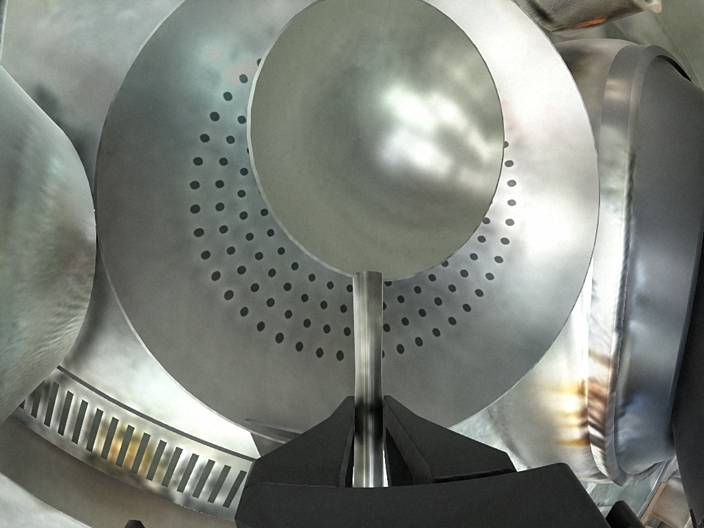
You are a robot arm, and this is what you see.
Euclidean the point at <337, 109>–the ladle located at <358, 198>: 5 centimeters
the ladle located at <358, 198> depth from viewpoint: 17 centimeters
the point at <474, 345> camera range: 20 centimeters
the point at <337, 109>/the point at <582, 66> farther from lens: the point at <582, 66>
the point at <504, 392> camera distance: 18 centimeters
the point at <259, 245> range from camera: 20 centimeters
